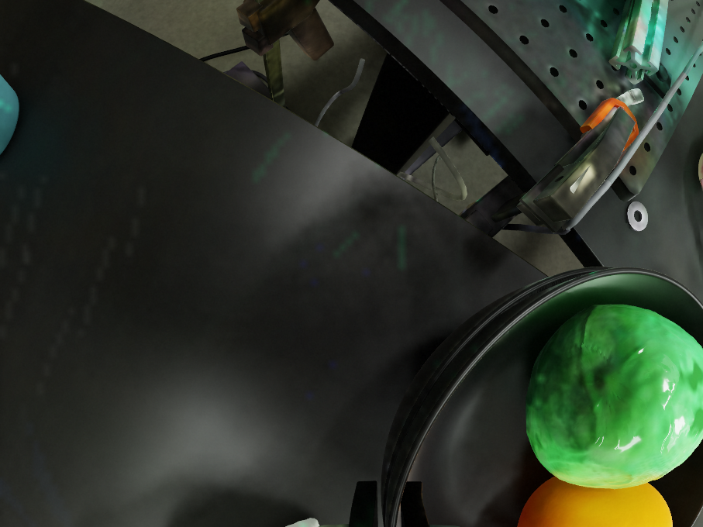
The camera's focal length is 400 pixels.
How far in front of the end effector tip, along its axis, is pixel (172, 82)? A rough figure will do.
4 cm.
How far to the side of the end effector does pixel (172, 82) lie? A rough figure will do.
12 cm to the left.
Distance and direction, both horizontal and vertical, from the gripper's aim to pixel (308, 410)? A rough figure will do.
4 cm to the left, then 2 cm up.
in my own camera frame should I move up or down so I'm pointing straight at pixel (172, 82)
Up.
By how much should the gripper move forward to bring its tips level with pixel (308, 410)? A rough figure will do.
6 cm.
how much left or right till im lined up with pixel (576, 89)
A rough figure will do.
11 cm to the right.
